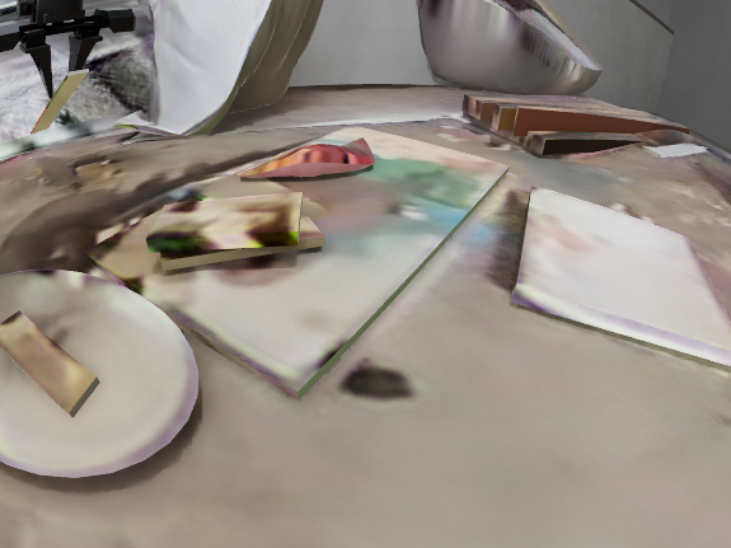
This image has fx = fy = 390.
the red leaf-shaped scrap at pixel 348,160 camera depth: 16 inches
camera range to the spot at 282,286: 10 inches
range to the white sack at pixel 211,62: 20 inches
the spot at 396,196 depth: 16 inches
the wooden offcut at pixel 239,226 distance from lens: 10 inches
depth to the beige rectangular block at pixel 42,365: 7 inches
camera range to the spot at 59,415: 6 inches
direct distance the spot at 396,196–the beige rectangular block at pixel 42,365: 13 inches
